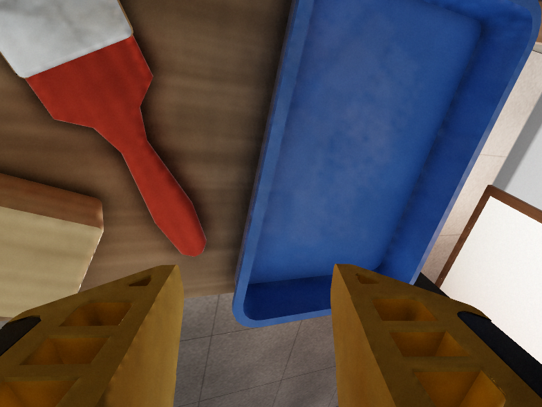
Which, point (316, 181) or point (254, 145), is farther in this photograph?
point (316, 181)

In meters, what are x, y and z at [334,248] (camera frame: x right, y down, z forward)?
(0.052, 0.037, 0.292)

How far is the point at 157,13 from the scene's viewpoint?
0.555ft

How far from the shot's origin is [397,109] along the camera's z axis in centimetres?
24.8

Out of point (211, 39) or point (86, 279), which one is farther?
point (86, 279)

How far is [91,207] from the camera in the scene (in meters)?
0.185

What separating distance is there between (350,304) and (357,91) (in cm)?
18.2

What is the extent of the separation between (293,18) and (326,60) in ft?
0.167

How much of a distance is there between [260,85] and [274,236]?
0.105 m

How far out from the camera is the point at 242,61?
19.5 centimetres

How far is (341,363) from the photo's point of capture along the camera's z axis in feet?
0.282

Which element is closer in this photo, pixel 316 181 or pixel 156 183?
pixel 156 183

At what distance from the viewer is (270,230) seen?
0.255 m

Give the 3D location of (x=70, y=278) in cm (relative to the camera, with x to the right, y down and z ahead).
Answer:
(-10.0, 3.8, 18.0)

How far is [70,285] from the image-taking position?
18.2 cm

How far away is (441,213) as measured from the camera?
0.280 m

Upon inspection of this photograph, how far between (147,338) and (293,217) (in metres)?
0.193

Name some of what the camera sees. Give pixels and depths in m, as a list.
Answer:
- brush [42, 0]: 0.139 m
- blue plastic tray [357, 152]: 0.252 m
